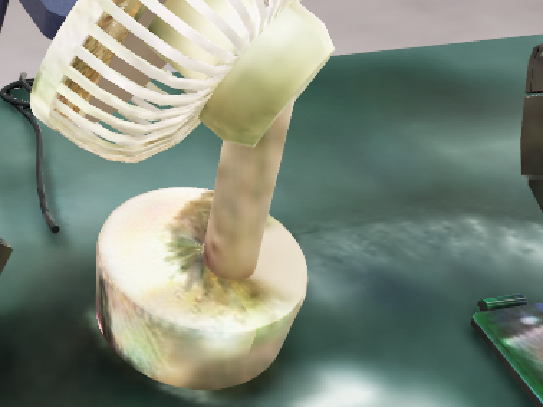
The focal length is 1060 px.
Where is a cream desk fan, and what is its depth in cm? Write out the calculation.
Pixel: (234, 309)
Edges: (31, 89), (290, 119)
Size in the image = √((290 - 31)² + (119 - 89)²) = 261 px
Real size ≈ 10.6 cm
Distance from the camera = focal length × real size / size in the image = 1060 × 10.6 / 261 = 43.0 cm
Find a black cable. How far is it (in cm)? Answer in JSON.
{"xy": [19, 105], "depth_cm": 65.3}
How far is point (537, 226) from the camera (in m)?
0.65
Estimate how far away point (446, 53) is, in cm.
82.4
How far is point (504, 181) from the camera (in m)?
0.68
